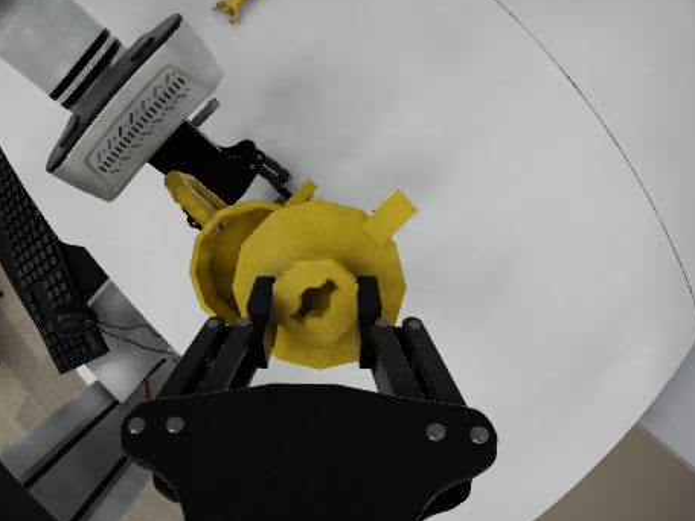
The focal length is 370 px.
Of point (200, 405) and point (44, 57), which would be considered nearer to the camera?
point (200, 405)

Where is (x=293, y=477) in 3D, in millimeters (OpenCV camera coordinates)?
(-11, 44, 65)

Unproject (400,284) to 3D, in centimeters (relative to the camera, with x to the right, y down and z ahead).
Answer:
(2.2, 1.0, 15.2)

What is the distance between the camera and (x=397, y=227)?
0.147m

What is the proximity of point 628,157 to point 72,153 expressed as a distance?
22.34 inches

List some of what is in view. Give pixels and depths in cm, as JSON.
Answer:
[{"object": "mouse", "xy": [72, 319], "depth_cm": 42.6}]

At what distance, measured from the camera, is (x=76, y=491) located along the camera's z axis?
13.10 inches

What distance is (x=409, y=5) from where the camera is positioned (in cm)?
34.7

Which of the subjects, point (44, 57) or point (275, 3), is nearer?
point (44, 57)

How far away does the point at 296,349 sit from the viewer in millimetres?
150

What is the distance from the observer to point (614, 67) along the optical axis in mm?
361

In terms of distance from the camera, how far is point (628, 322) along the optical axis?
15.91 inches

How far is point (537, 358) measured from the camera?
40.2cm

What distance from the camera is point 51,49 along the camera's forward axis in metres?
0.133

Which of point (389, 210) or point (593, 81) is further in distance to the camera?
point (593, 81)

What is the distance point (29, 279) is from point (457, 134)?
0.668 metres

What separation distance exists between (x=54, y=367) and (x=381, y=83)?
63.79 inches

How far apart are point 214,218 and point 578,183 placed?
0.410 metres
